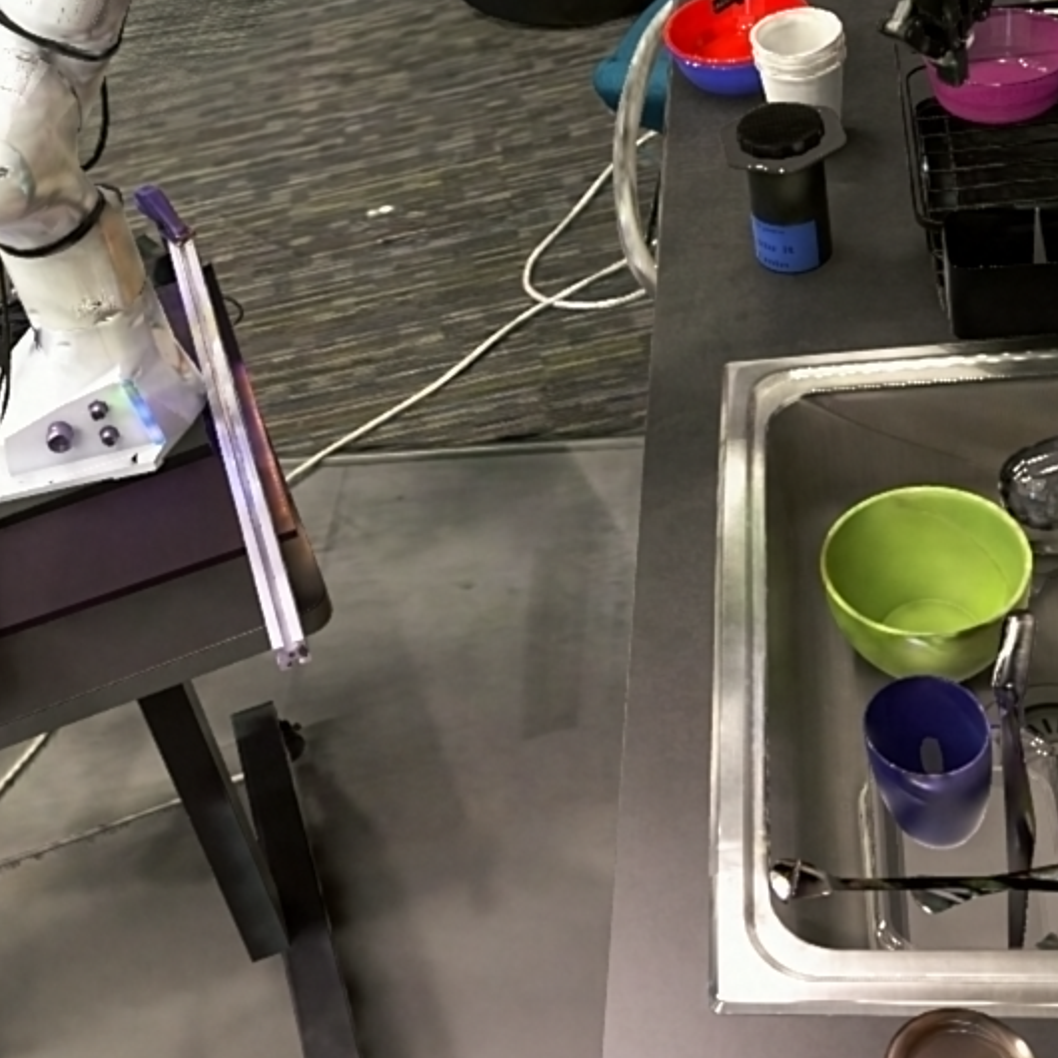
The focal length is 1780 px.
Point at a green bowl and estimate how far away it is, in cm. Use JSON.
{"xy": [913, 609], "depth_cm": 134.1}
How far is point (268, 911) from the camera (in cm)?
196.4
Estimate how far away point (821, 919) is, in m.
1.16
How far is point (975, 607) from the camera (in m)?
1.32
